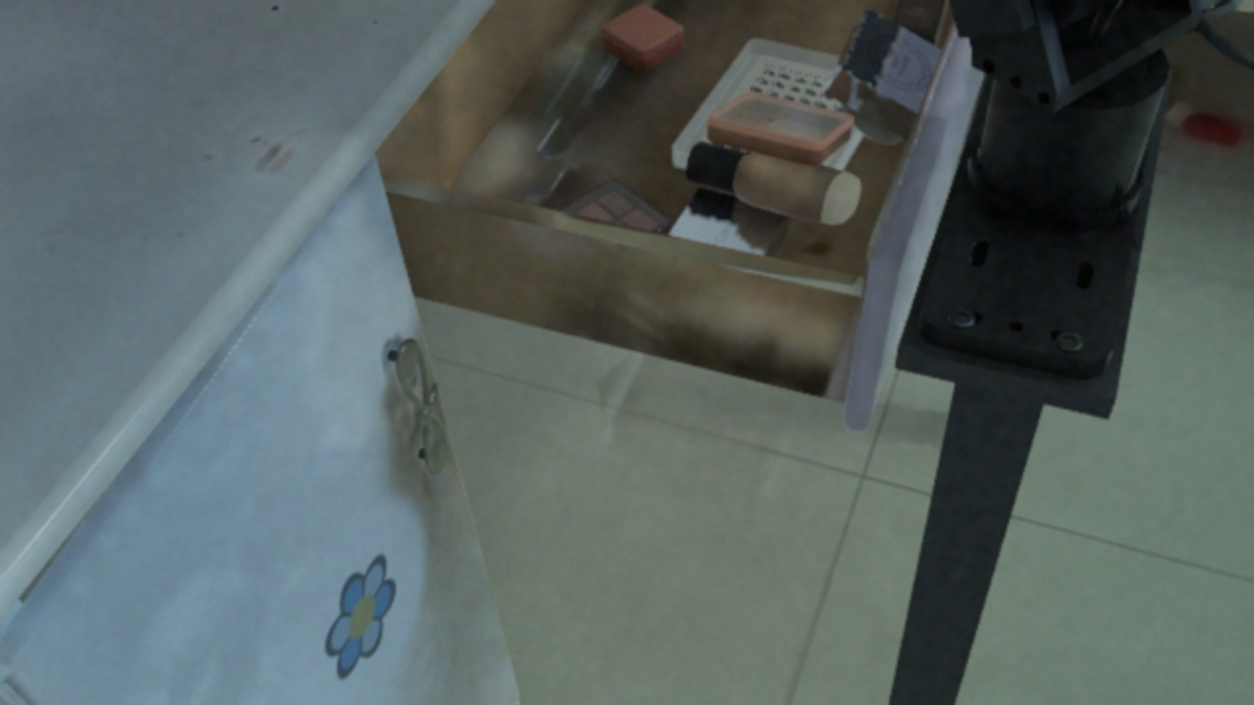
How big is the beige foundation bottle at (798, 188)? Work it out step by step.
Physical size ≈ 7.3 cm
Edges: (735, 176), (858, 201)
Size in pixels = √((858 − 735)² + (201 − 176)²) = 126 px
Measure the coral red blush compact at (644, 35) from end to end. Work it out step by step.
Physical size ≈ 4.9 cm
Edges: (612, 54), (673, 19)
Size in pixels = √((673 − 612)² + (54 − 19)²) = 70 px
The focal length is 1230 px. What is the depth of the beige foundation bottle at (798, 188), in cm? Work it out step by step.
Depth = focal length × physical size ÷ size in pixels = 1230 × 7.3 ÷ 126 = 71.3 cm
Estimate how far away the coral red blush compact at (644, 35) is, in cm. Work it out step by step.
Depth = focal length × physical size ÷ size in pixels = 1230 × 4.9 ÷ 70 = 86.1 cm
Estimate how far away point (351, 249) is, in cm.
62.2
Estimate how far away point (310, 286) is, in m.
0.595
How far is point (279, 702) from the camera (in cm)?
66.8
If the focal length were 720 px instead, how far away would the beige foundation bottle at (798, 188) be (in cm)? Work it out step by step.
Depth = focal length × physical size ÷ size in pixels = 720 × 7.3 ÷ 126 = 41.7 cm
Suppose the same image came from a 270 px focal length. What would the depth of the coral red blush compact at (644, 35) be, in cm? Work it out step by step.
Depth = focal length × physical size ÷ size in pixels = 270 × 4.9 ÷ 70 = 18.9 cm
